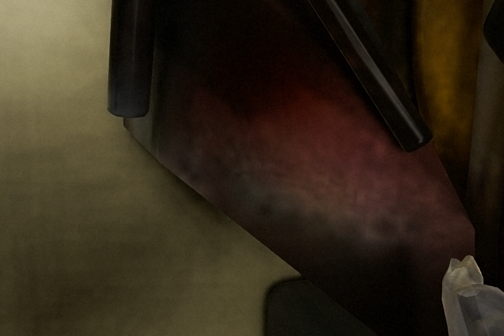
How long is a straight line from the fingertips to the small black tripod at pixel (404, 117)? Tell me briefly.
About 48 millimeters.
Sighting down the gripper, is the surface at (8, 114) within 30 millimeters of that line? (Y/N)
N
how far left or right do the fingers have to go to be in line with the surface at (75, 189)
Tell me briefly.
About 48 millimeters left.
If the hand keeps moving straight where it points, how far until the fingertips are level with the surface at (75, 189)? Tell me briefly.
Still 123 millimeters.
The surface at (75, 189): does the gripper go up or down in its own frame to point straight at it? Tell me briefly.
Move down.
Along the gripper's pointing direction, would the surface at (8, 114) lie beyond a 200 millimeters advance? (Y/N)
N
